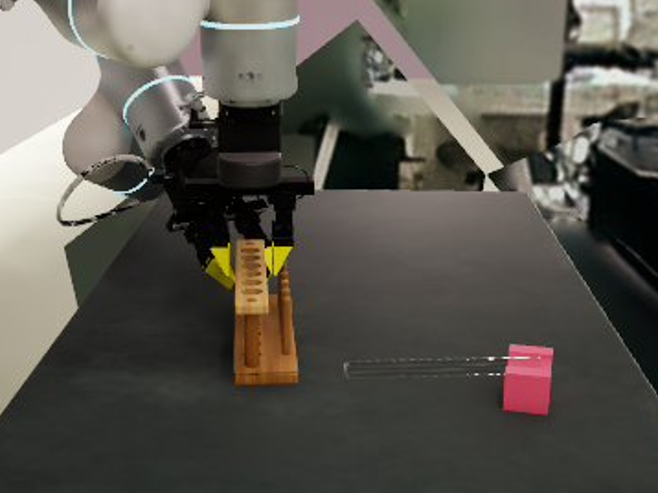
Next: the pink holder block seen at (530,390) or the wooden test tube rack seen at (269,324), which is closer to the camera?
the pink holder block
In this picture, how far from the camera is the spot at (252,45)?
102.8 centimeters
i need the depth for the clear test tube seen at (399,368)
106.9 centimeters
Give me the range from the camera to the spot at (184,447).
93.5 centimeters
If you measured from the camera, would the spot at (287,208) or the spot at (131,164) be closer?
the spot at (287,208)
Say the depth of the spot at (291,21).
104.3 centimeters
